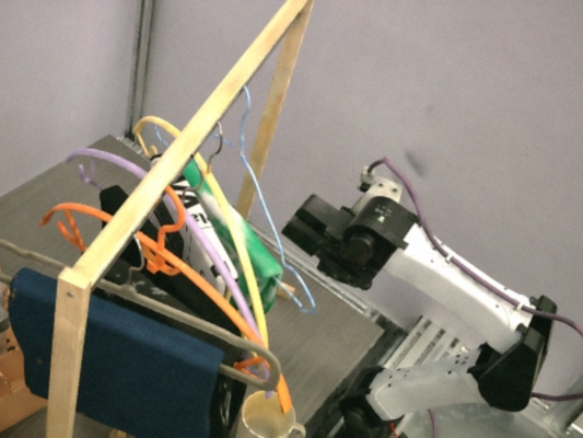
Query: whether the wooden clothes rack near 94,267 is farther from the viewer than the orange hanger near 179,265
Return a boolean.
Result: False
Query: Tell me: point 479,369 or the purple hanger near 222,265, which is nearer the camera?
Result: The purple hanger near 222,265.
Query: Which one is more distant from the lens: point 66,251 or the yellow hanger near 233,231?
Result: Point 66,251.
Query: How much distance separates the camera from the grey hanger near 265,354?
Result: 77.2 cm.
